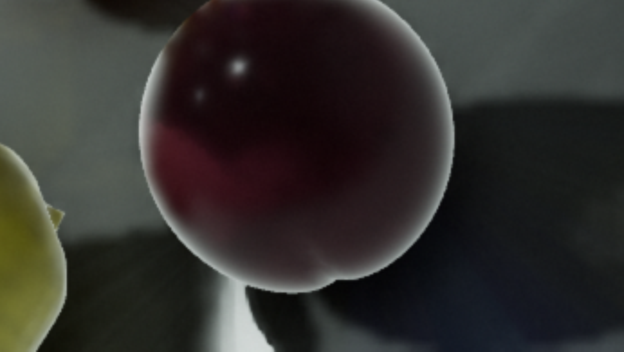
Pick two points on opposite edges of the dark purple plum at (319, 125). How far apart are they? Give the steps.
Actual size ≈ 5.0 cm
Opposite edges: (144, 173), (447, 91)
Apparent size = sqrt((447 - 144)^2 + (173 - 91)^2) = 314 px
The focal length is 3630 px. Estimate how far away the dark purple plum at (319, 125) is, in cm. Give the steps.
Depth = focal length * actual size / apparent size = 3630 * 5.0 / 314 = 57.8 cm
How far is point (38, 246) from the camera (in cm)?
59.5
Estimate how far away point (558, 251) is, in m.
0.591
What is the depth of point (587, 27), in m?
0.618
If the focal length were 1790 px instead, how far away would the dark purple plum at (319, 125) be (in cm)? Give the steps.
Depth = focal length * actual size / apparent size = 1790 * 5.0 / 314 = 28.5 cm
